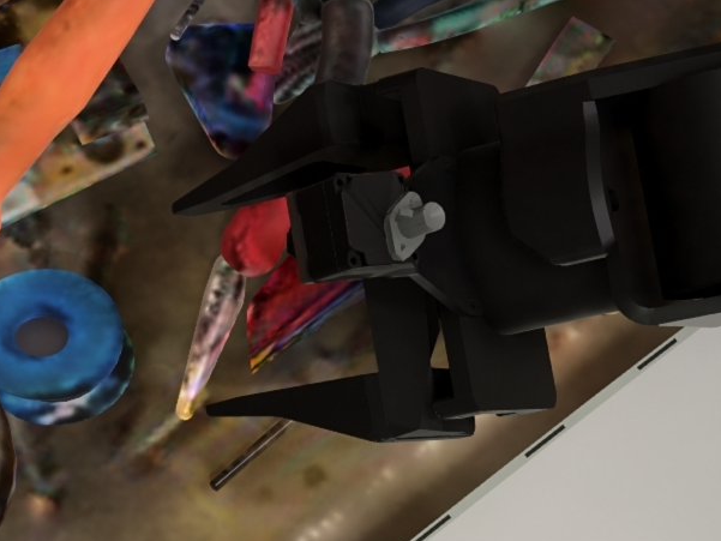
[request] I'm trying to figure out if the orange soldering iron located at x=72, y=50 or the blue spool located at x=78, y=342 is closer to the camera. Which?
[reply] The orange soldering iron
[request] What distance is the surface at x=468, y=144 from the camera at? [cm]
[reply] 76.8 cm
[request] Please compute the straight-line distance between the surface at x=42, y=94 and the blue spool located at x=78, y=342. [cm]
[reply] 13.2 cm
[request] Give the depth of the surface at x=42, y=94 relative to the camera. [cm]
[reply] 71.8 cm
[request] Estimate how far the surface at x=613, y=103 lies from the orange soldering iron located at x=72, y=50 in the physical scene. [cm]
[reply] 15.5 cm
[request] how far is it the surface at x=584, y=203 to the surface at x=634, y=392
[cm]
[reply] 11.6 cm
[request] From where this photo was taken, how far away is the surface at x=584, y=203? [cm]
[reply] 71.5 cm
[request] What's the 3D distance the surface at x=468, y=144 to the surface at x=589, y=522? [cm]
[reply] 12.5 cm
